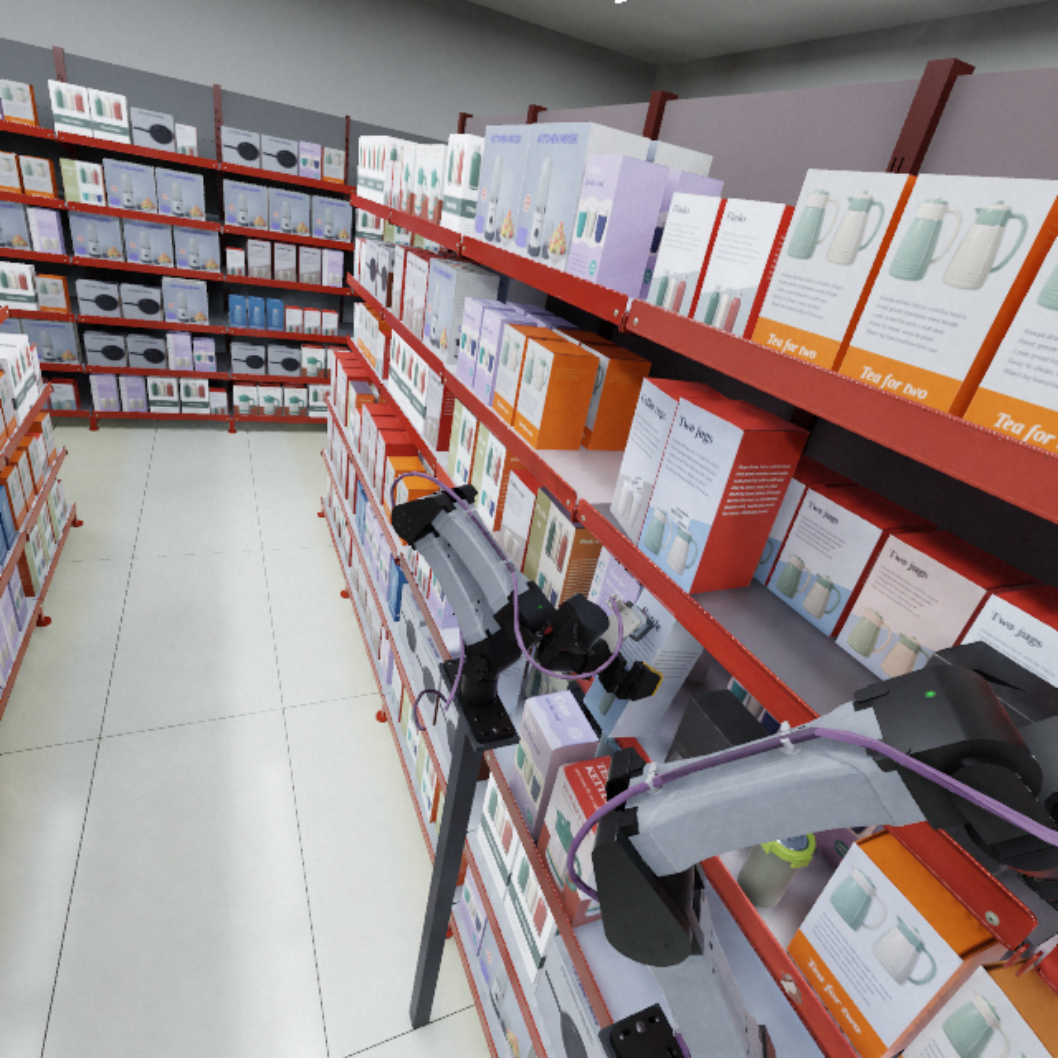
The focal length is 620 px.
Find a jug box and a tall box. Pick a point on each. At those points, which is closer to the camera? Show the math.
Jug box: pixel (700, 541), depth: about 93.3 cm
Tall box: pixel (647, 414), depth: about 105.7 cm
Compare the depths: 93.3 < 105.7
Closer to the camera: jug box
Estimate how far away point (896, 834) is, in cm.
64.6
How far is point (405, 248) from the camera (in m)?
2.341
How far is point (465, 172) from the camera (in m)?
1.747
